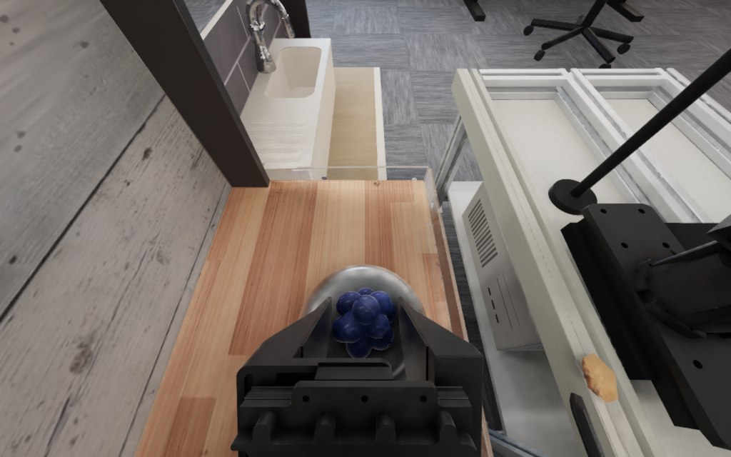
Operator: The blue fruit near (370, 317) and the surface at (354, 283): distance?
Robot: 5.0 centimetres
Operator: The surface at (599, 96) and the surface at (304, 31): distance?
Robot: 60.3 centimetres
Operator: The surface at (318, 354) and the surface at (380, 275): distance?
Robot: 7.9 centimetres
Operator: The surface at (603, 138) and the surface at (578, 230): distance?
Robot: 24.0 centimetres
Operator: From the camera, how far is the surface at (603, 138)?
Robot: 38.7 centimetres
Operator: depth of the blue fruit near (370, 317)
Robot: 14.5 centimetres
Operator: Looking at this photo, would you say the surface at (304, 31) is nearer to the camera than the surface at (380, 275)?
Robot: nope
